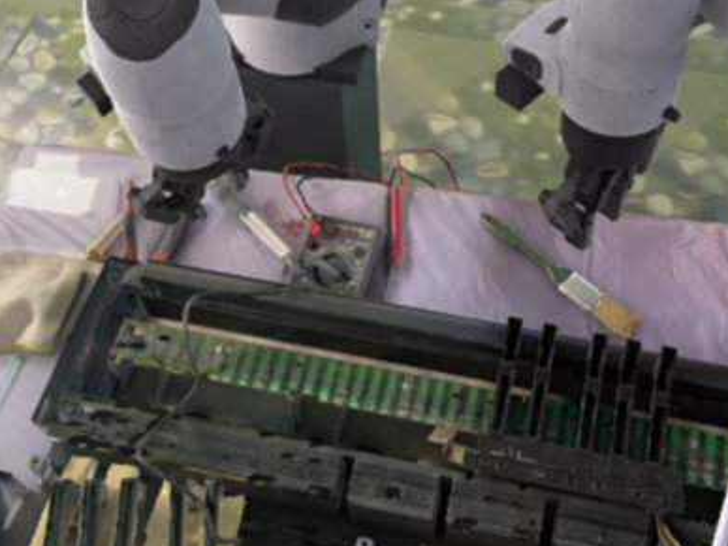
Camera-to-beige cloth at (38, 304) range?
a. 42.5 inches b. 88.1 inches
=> a
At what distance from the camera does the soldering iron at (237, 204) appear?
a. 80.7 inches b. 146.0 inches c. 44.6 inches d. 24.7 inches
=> c
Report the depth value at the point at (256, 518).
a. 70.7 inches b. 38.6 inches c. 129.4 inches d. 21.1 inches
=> b
